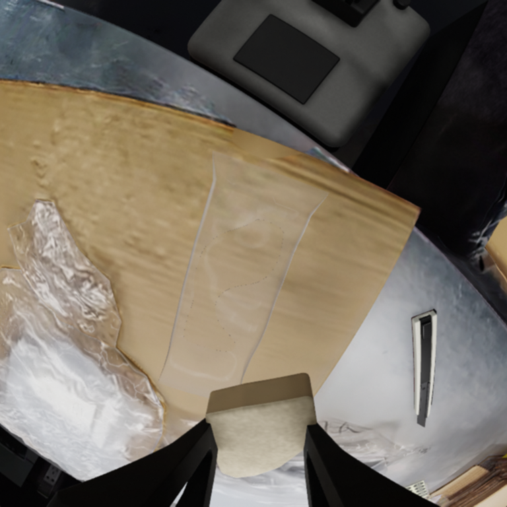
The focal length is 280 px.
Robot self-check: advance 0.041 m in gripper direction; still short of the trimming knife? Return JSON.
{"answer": true}
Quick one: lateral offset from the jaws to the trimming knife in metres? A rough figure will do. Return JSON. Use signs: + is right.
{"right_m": 0.13}
